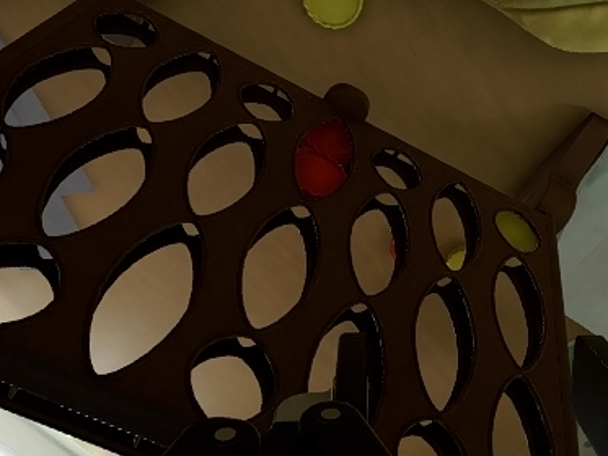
From the lens, the spot at (52,326) is about 7in away.
In this photo, of the spot at (17,72) and the spot at (440,100), the one closer to the camera is the spot at (17,72).
The photo places the spot at (271,434) at a depth of 5in.
The estimated distance from the spot at (440,100) to the spot at (559,69) is 3in.
